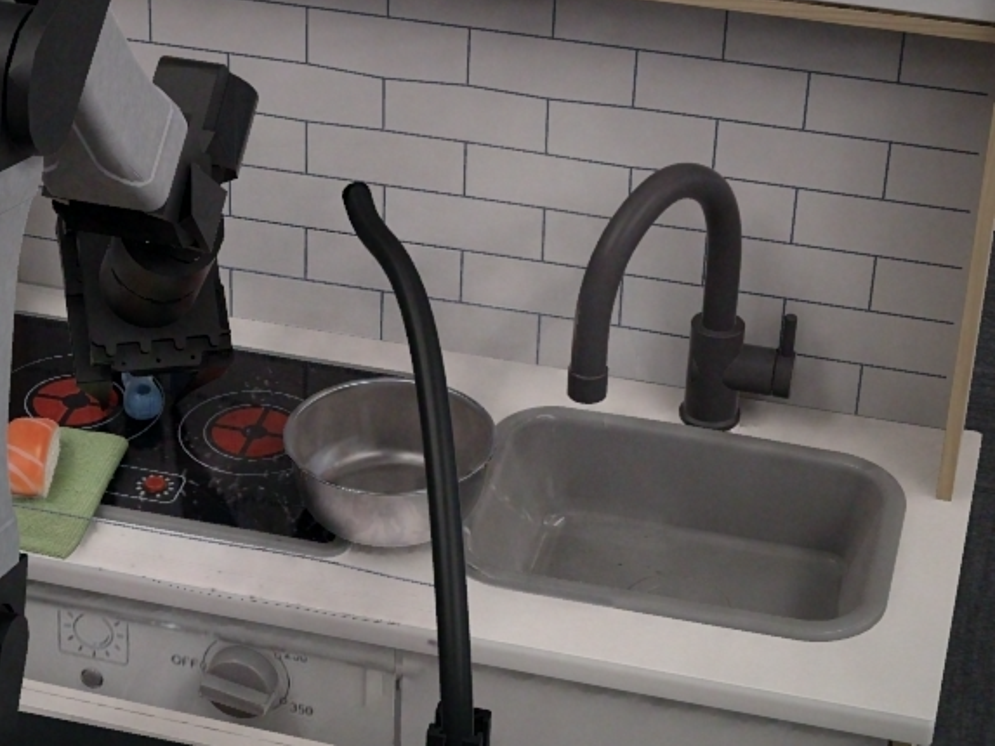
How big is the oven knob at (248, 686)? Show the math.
Real span: about 4.2 cm
Endpoints: (206, 665), (274, 699)
Apparent span = sqrt((274 - 206)^2 + (699 - 665)^2) = 76 px
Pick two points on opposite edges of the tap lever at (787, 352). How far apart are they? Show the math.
Real span: about 5.1 cm
Endpoints: (779, 397), (795, 315)
Apparent span = sqrt((795 - 779)^2 + (397 - 315)^2) = 84 px
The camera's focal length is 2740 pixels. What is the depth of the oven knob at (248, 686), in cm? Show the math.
Distance = focal length * real span / apparent span = 2740 * 4.2 / 76 = 151.4 cm
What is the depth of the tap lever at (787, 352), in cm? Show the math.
Distance = focal length * real span / apparent span = 2740 * 5.1 / 84 = 166.4 cm
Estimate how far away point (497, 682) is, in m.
1.49
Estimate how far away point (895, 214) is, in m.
1.58
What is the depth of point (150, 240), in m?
1.42
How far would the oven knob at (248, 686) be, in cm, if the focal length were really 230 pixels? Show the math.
Distance = focal length * real span / apparent span = 230 * 4.2 / 76 = 12.7 cm
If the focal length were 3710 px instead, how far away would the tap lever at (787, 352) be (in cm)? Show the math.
Distance = focal length * real span / apparent span = 3710 * 5.1 / 84 = 225.2 cm
